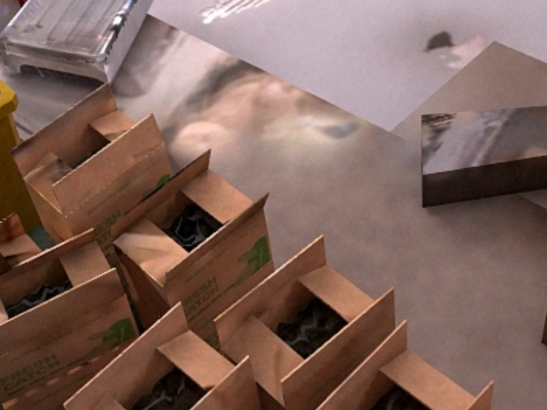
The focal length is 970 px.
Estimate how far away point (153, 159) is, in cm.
136.6
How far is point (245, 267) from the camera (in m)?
1.337
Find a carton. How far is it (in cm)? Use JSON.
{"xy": [209, 239], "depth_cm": 121.3}
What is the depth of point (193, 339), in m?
1.157
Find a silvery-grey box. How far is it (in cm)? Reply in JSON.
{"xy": [101, 21], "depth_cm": 196.3}
